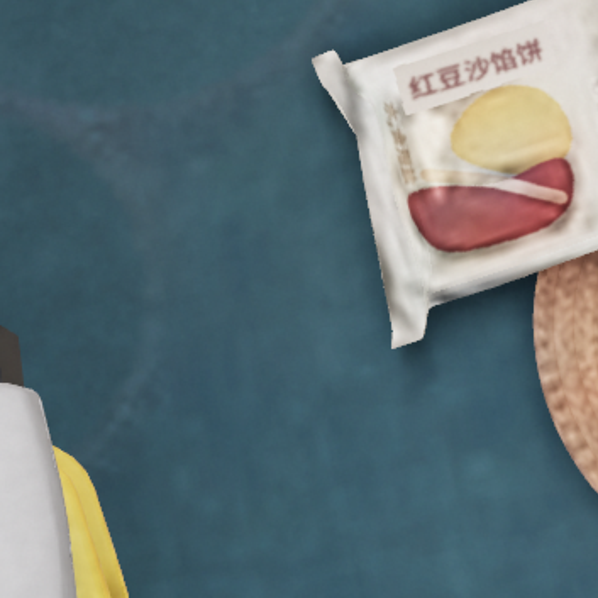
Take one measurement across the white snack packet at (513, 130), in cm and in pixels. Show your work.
Actual size ≈ 8.0 cm
Endpoints: (482, 18), (552, 265)
Size in pixels = √((552 - 482)² + (265 - 18)²) = 257 px
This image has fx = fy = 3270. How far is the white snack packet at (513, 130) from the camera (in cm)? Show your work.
Distance from the camera = focal length · actual size / size in pixels = 3270 · 8.0 / 257 = 101.8 cm
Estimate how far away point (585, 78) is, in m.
1.013
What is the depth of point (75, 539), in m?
0.745
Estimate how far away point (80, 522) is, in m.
0.746
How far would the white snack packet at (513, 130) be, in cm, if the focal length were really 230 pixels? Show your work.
Distance from the camera = focal length · actual size / size in pixels = 230 · 8.0 / 257 = 7.2 cm
